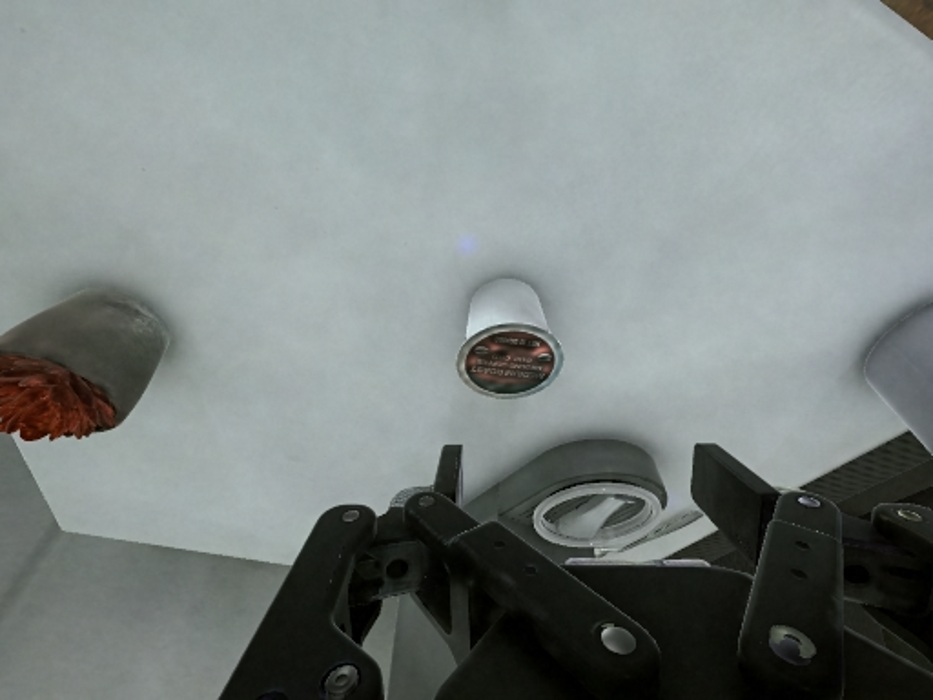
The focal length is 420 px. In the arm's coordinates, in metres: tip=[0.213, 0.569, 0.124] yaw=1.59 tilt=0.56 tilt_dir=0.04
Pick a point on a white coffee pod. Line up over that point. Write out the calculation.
White coffee pod: at (522, 343)
Where the gripper would land: (553, 367)
Offset right in the image: about -0.015 m
Offset up in the image: about 0.016 m
Image right, in the arm's axes = (cos(yaw), sin(yaw)) = (cos(1.59), sin(1.59)) = (-0.019, 1.000)
Image up, in the arm's axes = (-sin(yaw), cos(yaw)) = (-1.000, -0.019)
Move = offset right * image right + offset up * image up = -0.015 * (-0.019, 1.000) + 0.016 * (-1.000, -0.019) = (-0.016, -0.015) m
Target = tip + move = (0.213, 0.569) + (-0.016, -0.015) = (0.197, 0.554) m
Distance to move = sqrt((-0.016)^2 + (-0.015)^2) = 0.022 m
Lined up to begin with (within 0.02 m)? 0.022 >= 0.02, so no
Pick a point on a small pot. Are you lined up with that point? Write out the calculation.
Small pot: at (75, 389)
Where the gripper would land: (553, 367)
Offset right in the image: about -0.217 m
Offset up in the image: about 0.010 m (as if seen from straight overhead; perspective puts the point's pixel below the landing spot)
Image right, in the arm's axes = (cos(yaw), sin(yaw)) = (cos(1.59), sin(1.59)) = (-0.019, 1.000)
Image up, in the arm's axes = (-sin(yaw), cos(yaw)) = (-1.000, -0.019)
Move = offset right * image right + offset up * image up = -0.217 * (-0.019, 1.000) + 0.010 * (-1.000, -0.019) = (-0.006, -0.217) m
Target = tip + move = (0.213, 0.569) + (-0.006, -0.217) = (0.207, 0.352) m
Distance to move = sqrt((-0.006)^2 + (-0.217)^2) = 0.217 m
Lined up (within 0.02 m)? 0.217 >= 0.02, so no
